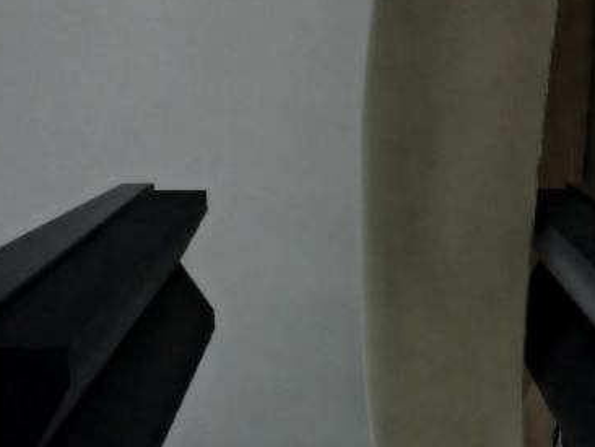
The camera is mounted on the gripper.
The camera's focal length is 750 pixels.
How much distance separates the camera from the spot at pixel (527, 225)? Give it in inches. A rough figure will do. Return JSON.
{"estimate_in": 3}
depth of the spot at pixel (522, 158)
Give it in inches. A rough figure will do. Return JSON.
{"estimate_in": 3}
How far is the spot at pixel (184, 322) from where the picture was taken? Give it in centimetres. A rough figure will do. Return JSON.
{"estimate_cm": 10}
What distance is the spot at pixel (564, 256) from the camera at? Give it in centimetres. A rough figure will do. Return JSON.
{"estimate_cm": 8}
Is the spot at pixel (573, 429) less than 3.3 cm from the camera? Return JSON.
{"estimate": false}
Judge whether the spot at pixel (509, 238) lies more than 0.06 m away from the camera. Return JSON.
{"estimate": true}
